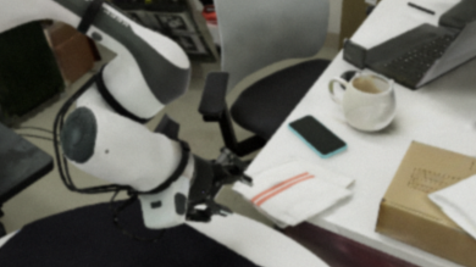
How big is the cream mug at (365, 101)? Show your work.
Actual size ≈ 14.6 cm
Edge pixels: (333, 101), (396, 101)
Apparent size = 396 - 333 = 63 px
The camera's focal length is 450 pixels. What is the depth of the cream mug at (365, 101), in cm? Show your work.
Depth = focal length × actual size / apparent size = 450 × 14.6 / 63 = 104.3 cm
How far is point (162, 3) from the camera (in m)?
2.426
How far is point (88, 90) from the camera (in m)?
0.610
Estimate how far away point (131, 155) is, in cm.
56.1
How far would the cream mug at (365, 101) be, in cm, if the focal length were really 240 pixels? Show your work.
Depth = focal length × actual size / apparent size = 240 × 14.6 / 63 = 55.6 cm
